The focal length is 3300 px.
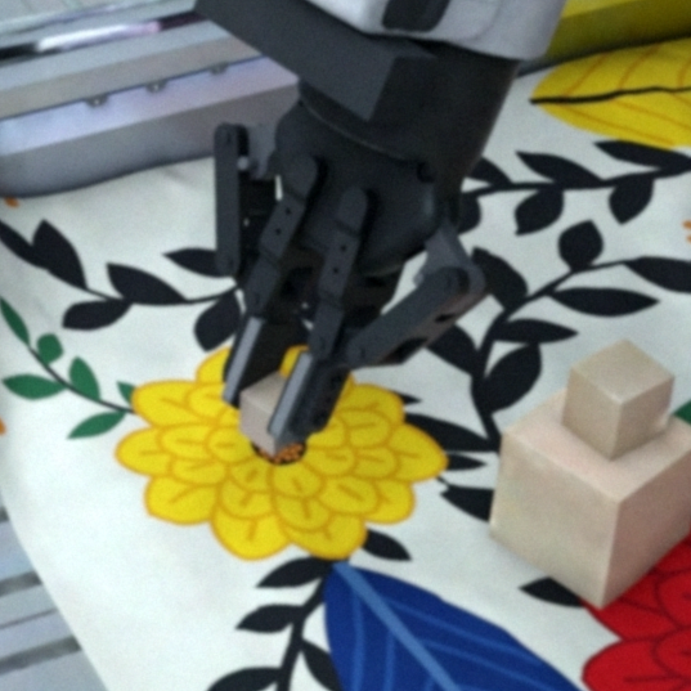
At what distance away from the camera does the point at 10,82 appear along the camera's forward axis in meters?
1.457

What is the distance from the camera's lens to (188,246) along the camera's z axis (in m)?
1.484

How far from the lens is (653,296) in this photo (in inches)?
58.56

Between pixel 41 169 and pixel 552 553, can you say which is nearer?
pixel 552 553

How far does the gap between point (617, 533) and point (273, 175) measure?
0.196 meters

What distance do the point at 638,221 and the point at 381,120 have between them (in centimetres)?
40.3

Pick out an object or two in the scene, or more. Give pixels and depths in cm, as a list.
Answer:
- large wooden cube (547,502): 131.9 cm

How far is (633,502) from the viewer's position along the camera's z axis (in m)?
1.299

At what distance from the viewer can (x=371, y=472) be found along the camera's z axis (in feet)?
4.515

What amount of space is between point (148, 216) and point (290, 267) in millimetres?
258

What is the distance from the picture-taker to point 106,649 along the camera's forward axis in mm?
1284

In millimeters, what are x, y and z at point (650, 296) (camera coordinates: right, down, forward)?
(137, -22, 1487)

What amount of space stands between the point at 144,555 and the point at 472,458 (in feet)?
0.506

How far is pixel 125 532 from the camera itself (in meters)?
1.334

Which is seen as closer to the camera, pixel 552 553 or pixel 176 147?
pixel 552 553

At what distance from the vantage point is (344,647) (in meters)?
1.296

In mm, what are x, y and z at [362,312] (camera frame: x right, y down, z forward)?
(6, -13, 1251)
